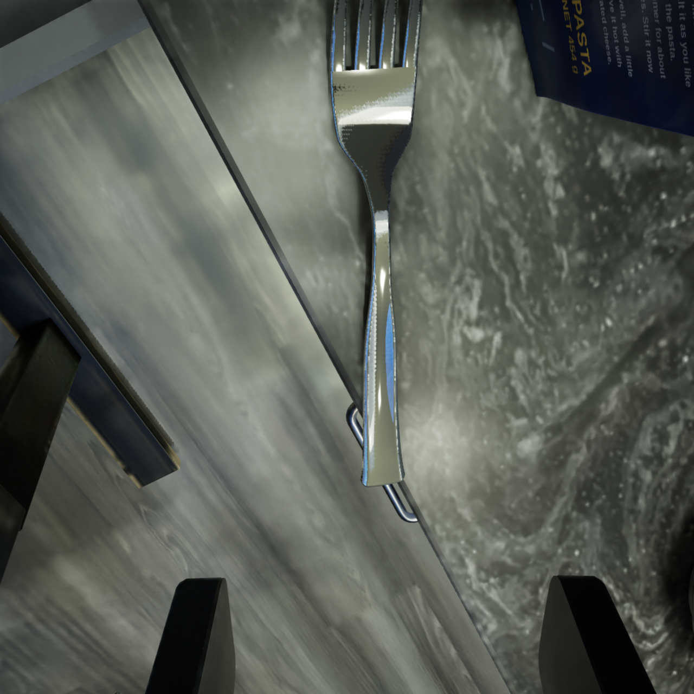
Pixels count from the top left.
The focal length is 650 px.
Along the gripper's pointing direction, the silver fork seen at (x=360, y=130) lies ahead of the fingertips by 12.8 centimetres.
Along the gripper's pointing direction, pixel (x=586, y=396) lies ahead of the fingertips by 14.7 centimetres.
Along the gripper's pointing direction, pixel (x=679, y=580) lies ahead of the fingertips by 15.9 centimetres.
Along the gripper's pointing direction, pixel (x=499, y=473) lies ahead of the fingertips by 14.1 centimetres.
